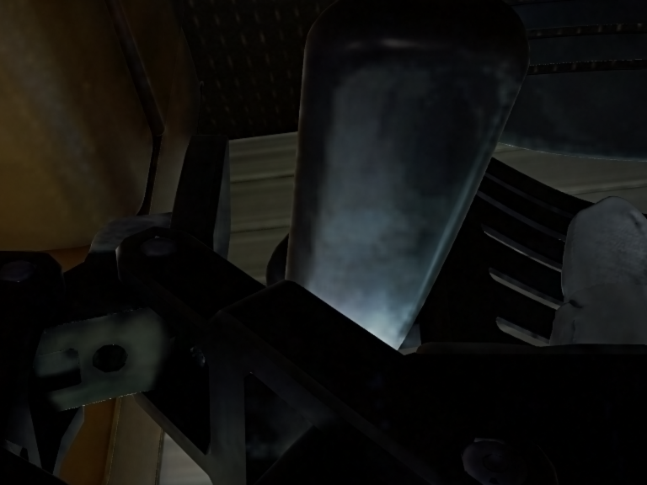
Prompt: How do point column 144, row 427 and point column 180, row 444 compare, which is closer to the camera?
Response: point column 180, row 444

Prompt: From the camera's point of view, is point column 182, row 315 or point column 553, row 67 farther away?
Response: point column 553, row 67

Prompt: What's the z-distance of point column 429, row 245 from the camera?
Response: 254 millimeters

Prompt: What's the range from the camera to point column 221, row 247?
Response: 141 millimeters

